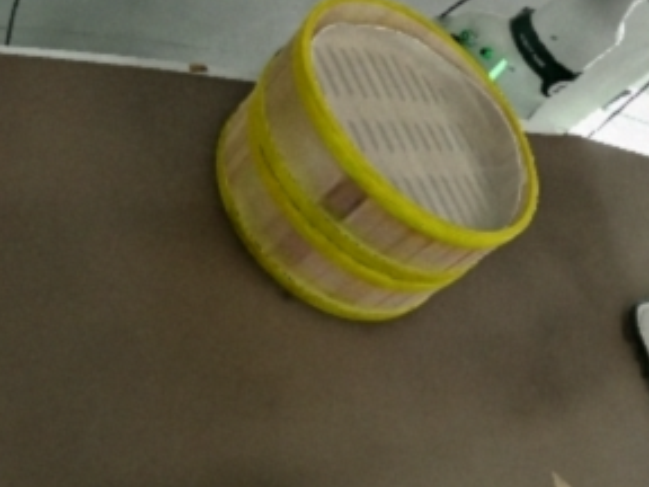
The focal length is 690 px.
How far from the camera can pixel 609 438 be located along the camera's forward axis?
0.626 m

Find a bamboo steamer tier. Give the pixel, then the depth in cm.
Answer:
(267, 237), 47.6 cm

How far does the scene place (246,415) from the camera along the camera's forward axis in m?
0.425

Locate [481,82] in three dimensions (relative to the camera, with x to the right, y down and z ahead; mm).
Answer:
(131, -138, 563)

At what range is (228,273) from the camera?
0.473 m

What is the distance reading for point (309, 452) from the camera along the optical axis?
0.436m

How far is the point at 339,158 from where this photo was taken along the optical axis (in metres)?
0.413

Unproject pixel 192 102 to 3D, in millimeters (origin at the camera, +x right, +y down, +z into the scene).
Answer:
(-106, -111, 533)

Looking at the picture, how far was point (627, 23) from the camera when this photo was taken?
177.1 centimetres

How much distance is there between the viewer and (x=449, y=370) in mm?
546

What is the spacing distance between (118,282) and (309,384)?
0.146 meters

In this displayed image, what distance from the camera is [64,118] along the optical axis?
456mm

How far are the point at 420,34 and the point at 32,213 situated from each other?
33.7 centimetres
